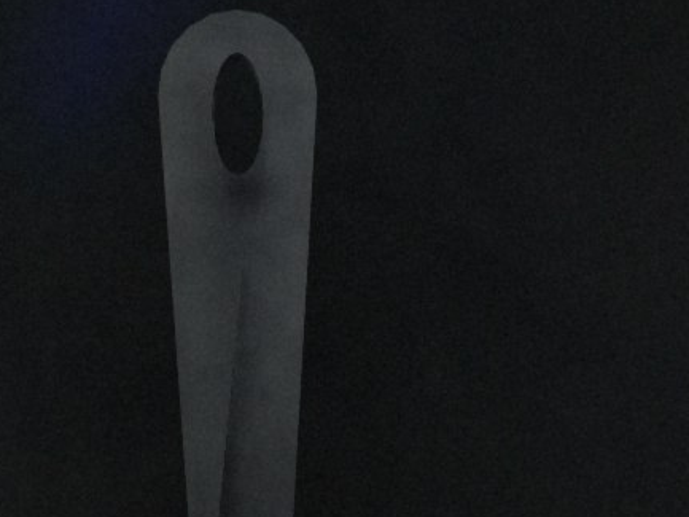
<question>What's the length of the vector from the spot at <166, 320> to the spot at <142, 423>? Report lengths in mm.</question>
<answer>34 millimeters.</answer>
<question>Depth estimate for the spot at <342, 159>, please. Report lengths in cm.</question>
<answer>21.3 centimeters.</answer>
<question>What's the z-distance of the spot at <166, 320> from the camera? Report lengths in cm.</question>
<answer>20.0 centimeters.</answer>
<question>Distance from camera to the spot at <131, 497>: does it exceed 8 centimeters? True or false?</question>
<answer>True.</answer>
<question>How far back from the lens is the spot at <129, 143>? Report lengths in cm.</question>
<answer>20.6 centimeters.</answer>
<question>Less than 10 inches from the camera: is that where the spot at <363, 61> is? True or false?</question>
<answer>True.</answer>
